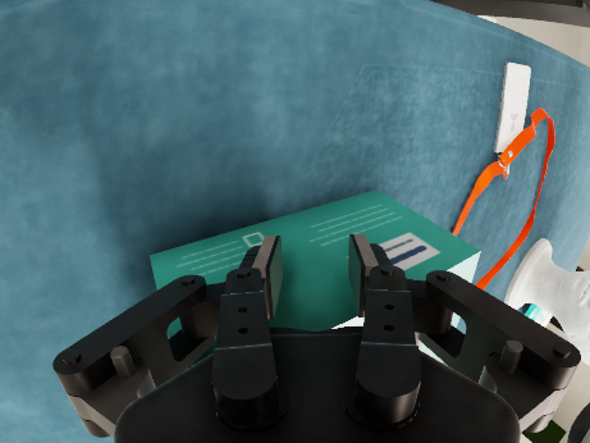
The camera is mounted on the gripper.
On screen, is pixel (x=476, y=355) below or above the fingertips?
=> Below
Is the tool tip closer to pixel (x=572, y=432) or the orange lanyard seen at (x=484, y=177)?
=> The orange lanyard seen at (x=484, y=177)
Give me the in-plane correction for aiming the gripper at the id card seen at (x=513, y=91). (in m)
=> Right: 0.201 m / up: 0.100 m
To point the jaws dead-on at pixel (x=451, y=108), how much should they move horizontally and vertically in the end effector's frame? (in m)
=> Right: 0.112 m / up: 0.073 m
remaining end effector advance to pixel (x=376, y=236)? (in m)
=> 0.040 m
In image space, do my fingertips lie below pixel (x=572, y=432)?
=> No
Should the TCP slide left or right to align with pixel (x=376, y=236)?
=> Right
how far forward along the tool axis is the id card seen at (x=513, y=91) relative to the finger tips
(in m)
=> 0.173 m
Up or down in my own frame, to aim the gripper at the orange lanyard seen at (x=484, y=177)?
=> Up
